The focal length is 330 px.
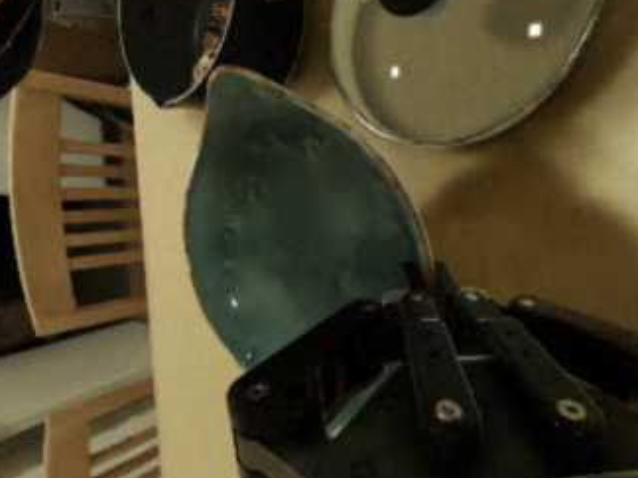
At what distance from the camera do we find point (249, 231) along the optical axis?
9.66 inches

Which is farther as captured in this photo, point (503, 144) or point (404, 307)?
point (503, 144)

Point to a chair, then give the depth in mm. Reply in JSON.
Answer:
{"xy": [40, 233], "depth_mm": 698}

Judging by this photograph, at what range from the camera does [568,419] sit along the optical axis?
0.06 metres

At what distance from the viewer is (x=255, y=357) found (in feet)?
0.81

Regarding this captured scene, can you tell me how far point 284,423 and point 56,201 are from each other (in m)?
0.80

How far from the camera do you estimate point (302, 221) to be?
212 mm

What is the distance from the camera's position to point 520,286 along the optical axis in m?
0.24

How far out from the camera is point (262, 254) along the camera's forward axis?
0.24 metres

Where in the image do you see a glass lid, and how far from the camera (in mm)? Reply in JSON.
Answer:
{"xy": [491, 20], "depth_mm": 192}

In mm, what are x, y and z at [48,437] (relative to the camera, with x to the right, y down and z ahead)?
(-470, 352, 696)

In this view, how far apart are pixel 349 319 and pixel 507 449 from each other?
0.186ft

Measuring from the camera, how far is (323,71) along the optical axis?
0.34 meters

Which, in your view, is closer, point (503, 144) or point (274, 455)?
point (274, 455)

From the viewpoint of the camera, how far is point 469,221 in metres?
0.26

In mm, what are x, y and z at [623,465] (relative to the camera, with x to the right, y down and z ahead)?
(58, 43, 57)

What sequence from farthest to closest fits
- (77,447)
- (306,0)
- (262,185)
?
(77,447), (306,0), (262,185)

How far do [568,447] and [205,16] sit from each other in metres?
0.54

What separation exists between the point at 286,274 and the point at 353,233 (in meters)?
0.07
